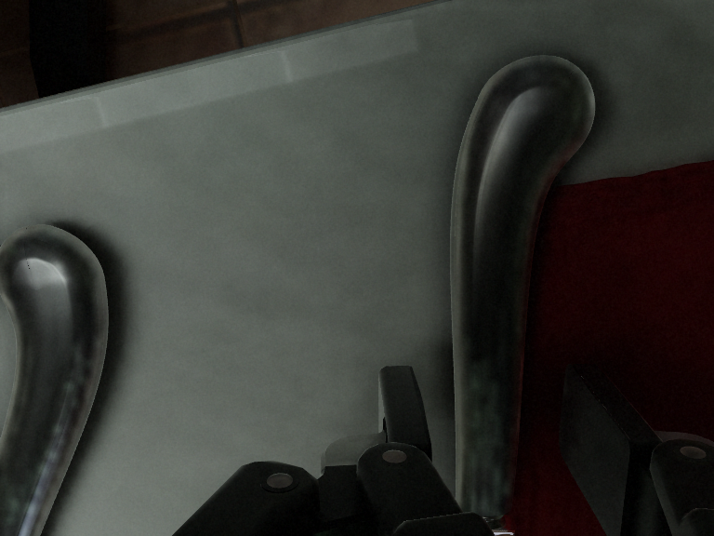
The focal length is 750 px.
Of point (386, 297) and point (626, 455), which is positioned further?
point (386, 297)

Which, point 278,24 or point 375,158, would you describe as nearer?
point 375,158

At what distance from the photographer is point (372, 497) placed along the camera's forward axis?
110 mm

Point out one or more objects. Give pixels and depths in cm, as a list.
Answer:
- silver knife [524,153]: 15.7 cm

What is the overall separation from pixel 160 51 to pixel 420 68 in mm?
955

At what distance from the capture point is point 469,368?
0.173 meters

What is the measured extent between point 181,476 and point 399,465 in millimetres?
96

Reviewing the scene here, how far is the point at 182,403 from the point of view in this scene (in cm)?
18.9

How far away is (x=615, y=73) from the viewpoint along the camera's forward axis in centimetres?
16.9

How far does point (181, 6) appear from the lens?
3.372 feet

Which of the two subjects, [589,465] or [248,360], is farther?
[248,360]

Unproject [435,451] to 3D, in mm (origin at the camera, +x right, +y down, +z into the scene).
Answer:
(20, 47, 193)

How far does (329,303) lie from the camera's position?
0.599ft

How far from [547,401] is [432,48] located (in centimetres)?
9.0

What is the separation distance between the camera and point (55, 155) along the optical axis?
0.172 metres

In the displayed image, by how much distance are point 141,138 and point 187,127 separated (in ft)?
0.036

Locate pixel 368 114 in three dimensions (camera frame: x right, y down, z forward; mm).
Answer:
(3, -35, 171)

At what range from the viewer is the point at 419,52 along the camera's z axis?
167 millimetres
